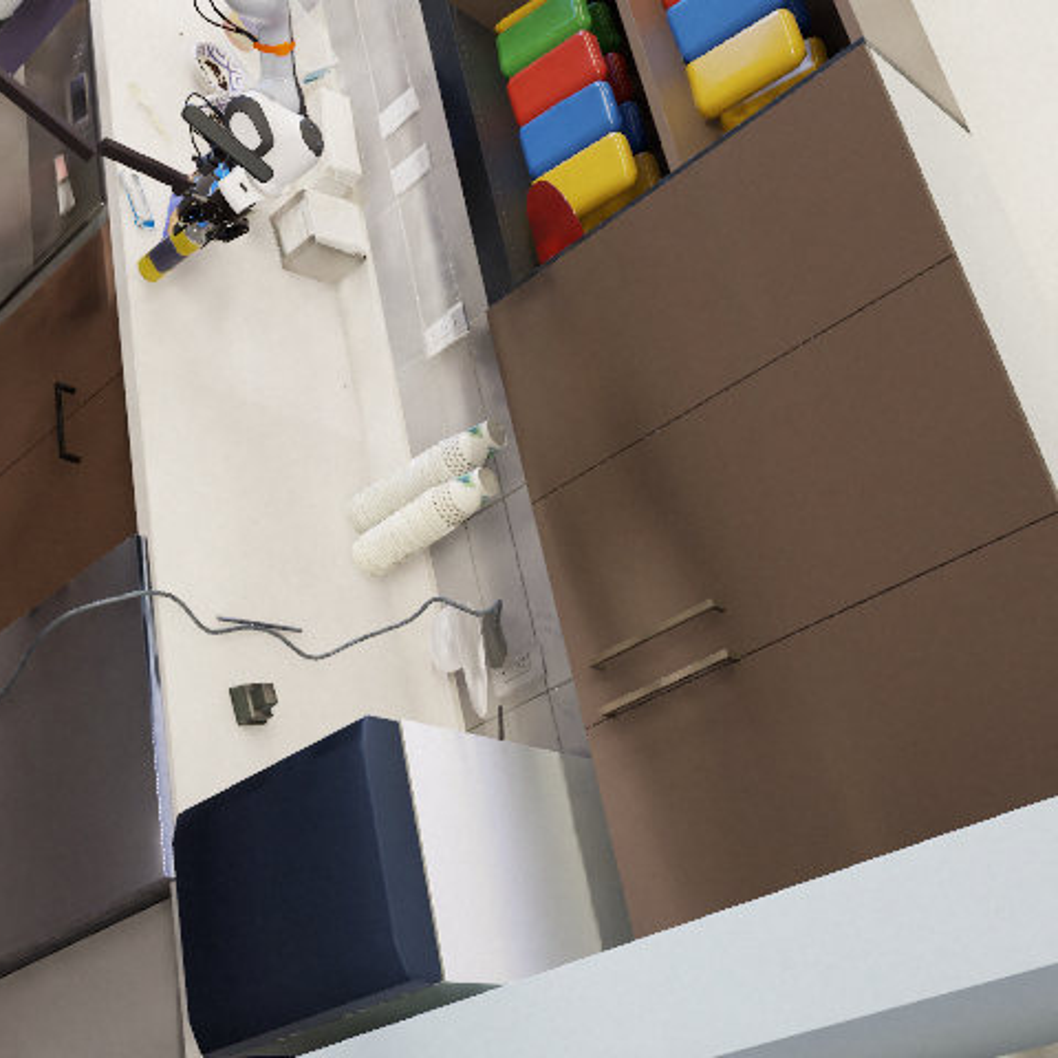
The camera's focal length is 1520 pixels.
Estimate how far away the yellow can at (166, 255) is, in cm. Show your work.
Actual size ~ 15.4 cm
Edge pixels: (141, 276), (201, 227)
Apparent size = sqrt((201 - 141)**2 + (276 - 227)**2) = 77 px
Distance from the camera = focal length * actual size / apparent size = 1520 * 15.4 / 77 = 304.0 cm
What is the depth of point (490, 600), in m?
2.846
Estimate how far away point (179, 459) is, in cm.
276.6
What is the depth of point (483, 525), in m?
2.903
